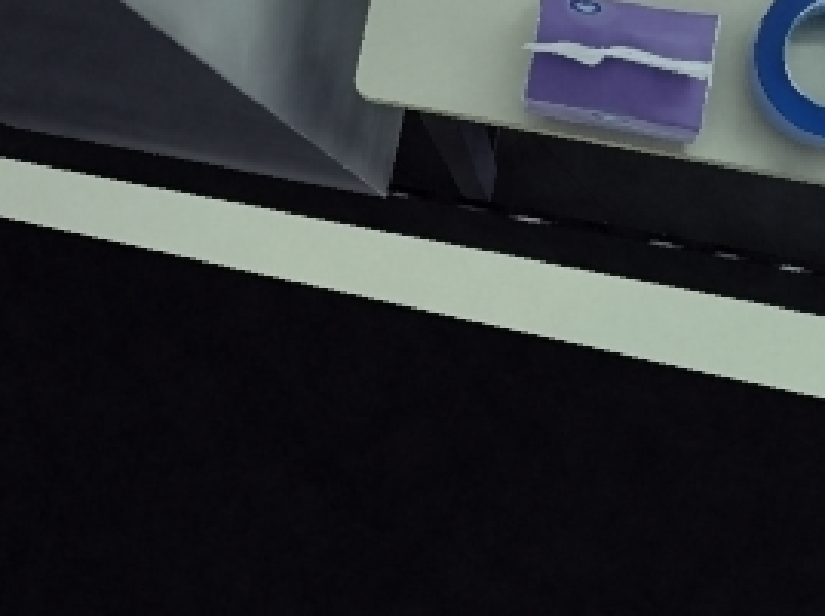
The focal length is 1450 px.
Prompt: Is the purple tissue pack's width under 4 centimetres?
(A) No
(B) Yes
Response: (A) No

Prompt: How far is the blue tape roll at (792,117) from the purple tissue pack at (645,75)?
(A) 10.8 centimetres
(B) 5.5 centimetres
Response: (A) 10.8 centimetres

